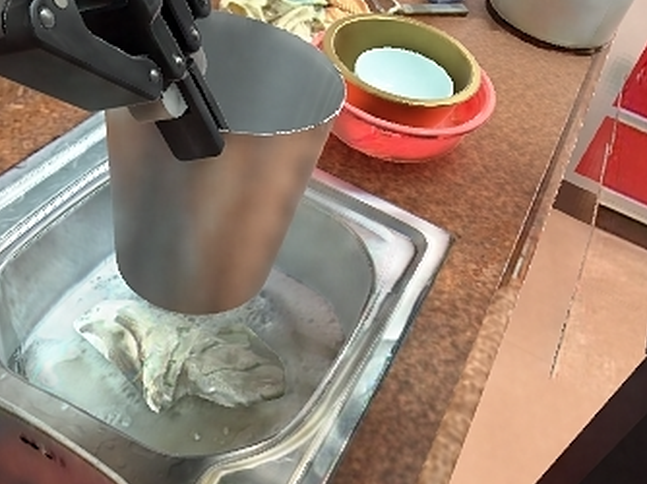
The z-distance from the camera to the surface at (338, 283) is 807 mm.
The surface at (593, 18) and the soaking cloth near (140, 332) differ in depth, and the closer of them is the soaking cloth near (140, 332).
The depth at the surface at (51, 8) is 184 mm.
The surface at (130, 260) sits 350 mm from the camera.
Of the surface at (214, 252) and the surface at (361, 39), the shallower in depth is the surface at (214, 252).
Seen from the camera, the surface at (390, 221) lies at a depth of 754 mm.
Measured in 3D, the distance from the soaking cloth near (140, 332) to the surface at (130, 260) is 413 mm.
The Euclidean distance from the surface at (51, 8) to the surface at (338, 283) measures 639 mm.
